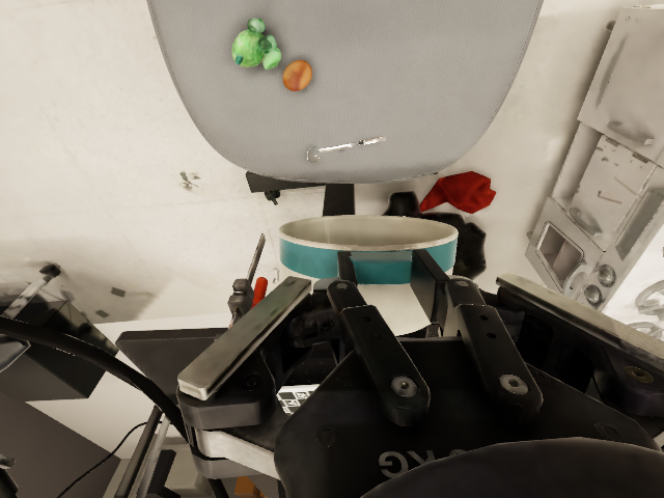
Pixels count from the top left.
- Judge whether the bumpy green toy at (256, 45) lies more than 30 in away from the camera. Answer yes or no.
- No.
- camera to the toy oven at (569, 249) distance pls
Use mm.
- Depth: 965 mm.
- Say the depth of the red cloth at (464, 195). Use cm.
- Somewhere near 110.1 cm.
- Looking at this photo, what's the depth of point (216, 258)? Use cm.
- Approximately 139.6 cm.
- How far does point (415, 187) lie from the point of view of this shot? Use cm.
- 113.3 cm from the camera.
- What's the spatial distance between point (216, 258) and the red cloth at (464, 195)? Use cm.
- It's about 105.0 cm.
